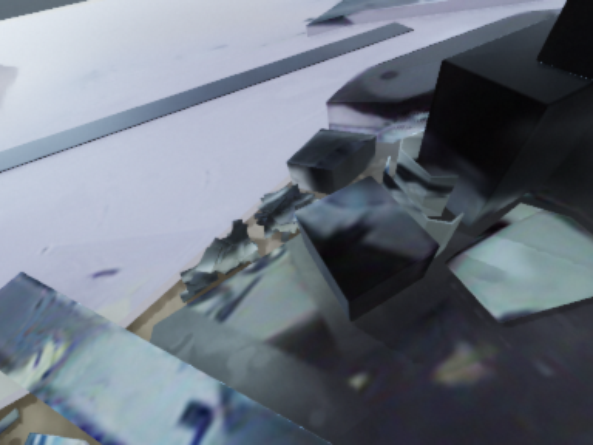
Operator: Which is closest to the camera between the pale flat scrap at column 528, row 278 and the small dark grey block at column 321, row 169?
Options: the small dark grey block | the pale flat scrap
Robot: the pale flat scrap
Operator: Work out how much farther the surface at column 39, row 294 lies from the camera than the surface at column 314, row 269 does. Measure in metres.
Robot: 0.023 meters
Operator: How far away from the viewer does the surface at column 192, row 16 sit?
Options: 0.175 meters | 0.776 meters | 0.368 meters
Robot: 0.368 meters
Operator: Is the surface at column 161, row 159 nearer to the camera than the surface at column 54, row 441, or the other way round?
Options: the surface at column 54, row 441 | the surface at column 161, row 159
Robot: the surface at column 54, row 441
